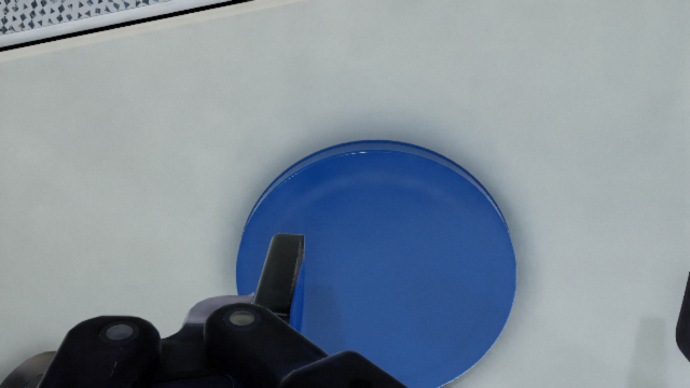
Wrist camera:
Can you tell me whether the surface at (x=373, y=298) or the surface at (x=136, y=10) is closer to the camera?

Out of the surface at (x=373, y=298) and the surface at (x=136, y=10), closest to the camera is the surface at (x=373, y=298).

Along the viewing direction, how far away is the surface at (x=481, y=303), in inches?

Judging by eye, the surface at (x=481, y=303) is 7.6 in from the camera.

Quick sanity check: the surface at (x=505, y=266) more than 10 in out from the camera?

no

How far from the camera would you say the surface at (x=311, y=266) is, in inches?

The scene depth at the surface at (x=311, y=266) is 7.5 in.

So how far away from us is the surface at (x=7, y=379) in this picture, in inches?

The range from the camera to the surface at (x=7, y=379) is 8.4 in.

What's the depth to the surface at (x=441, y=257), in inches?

The surface at (x=441, y=257) appears at a camera distance of 7.4 in.

